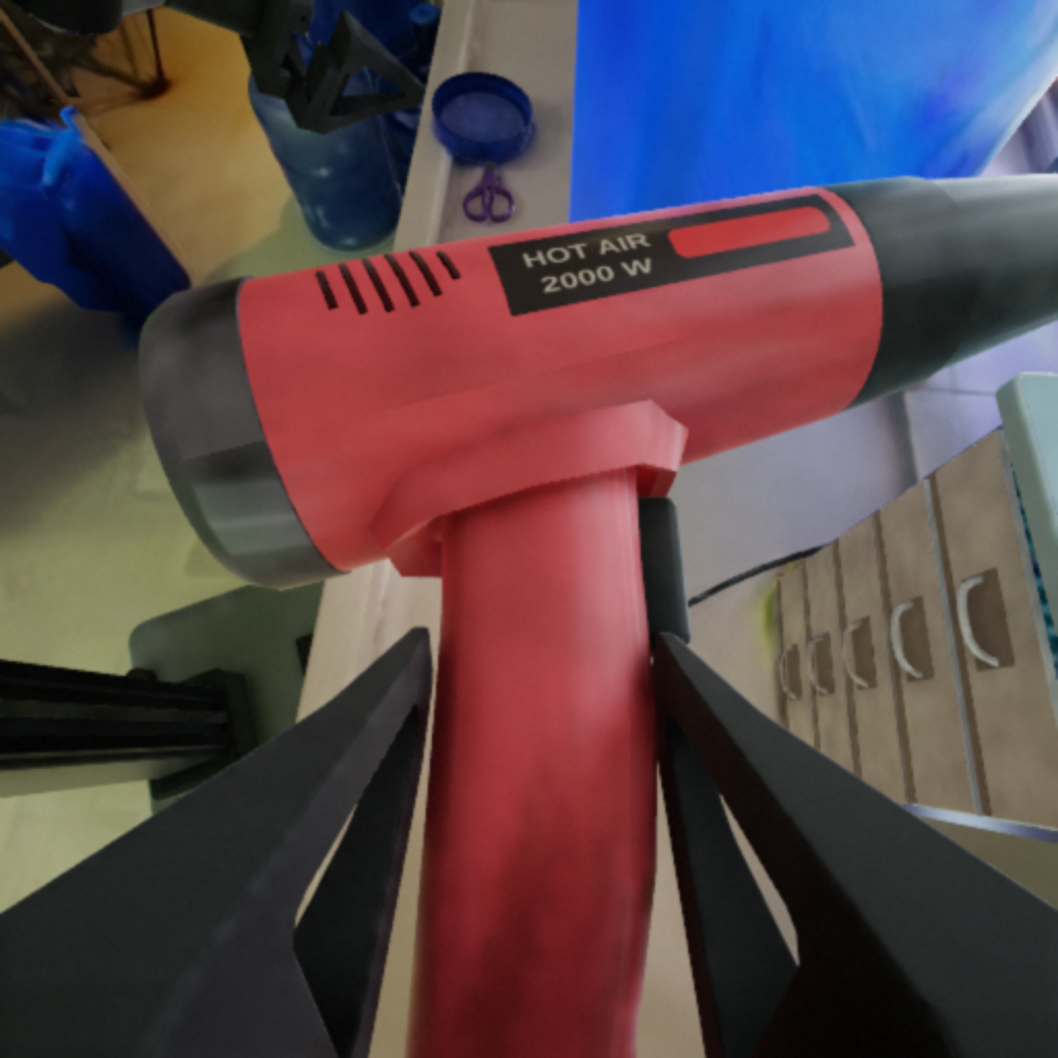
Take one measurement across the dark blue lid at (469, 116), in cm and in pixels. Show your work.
True span ≈ 11.9 cm
Edges: (433, 116), (532, 116)
Span in pixels = 532 − 433 = 99 px
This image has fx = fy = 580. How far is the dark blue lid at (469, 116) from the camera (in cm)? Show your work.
Distance = focal length × true span ÷ span in pixels = 580 × 11.9 ÷ 99 = 69.7 cm
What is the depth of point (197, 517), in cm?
11.2
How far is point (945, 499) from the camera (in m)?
0.29
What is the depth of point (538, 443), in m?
0.12
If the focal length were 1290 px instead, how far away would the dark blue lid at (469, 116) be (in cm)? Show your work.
Distance = focal length × true span ÷ span in pixels = 1290 × 11.9 ÷ 99 = 155.1 cm
